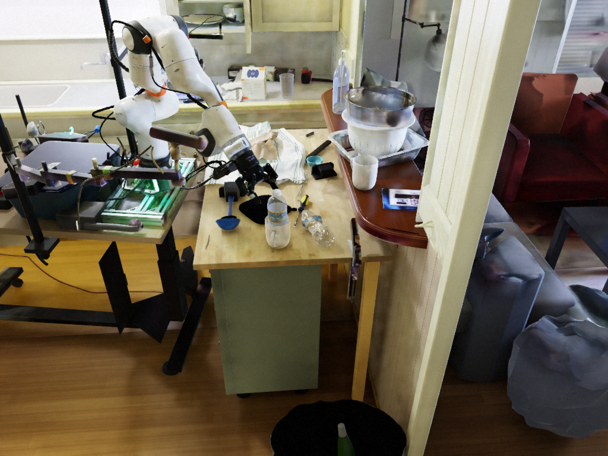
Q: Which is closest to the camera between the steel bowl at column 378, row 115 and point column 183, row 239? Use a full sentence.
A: Comparing the steel bowl at column 378, row 115 with point column 183, row 239, the nearer to the camera is the steel bowl at column 378, row 115.
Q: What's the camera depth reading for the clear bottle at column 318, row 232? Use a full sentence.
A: The clear bottle at column 318, row 232 has a depth from the camera of 1.65 meters.
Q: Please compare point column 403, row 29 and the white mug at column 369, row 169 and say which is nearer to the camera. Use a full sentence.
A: Looking at point column 403, row 29 and the white mug at column 369, row 169, the camera sits closer to the white mug at column 369, row 169.
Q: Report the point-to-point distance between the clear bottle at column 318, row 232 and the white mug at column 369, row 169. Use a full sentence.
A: The estimated distance from the white mug at column 369, row 169 to the clear bottle at column 318, row 232 is 0.27 meters.
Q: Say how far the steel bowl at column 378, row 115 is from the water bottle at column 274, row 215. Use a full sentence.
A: The estimated distance from the water bottle at column 274, row 215 to the steel bowl at column 378, row 115 is 0.50 meters.
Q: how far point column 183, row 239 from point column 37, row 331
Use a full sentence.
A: As the crow flies, point column 183, row 239 to point column 37, row 331 is 1.01 meters.
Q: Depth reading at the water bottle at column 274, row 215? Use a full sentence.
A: The picture puts the water bottle at column 274, row 215 at a depth of 1.58 meters.
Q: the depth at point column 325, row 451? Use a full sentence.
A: Relative to the camera, point column 325, row 451 sits at a depth of 1.78 meters.
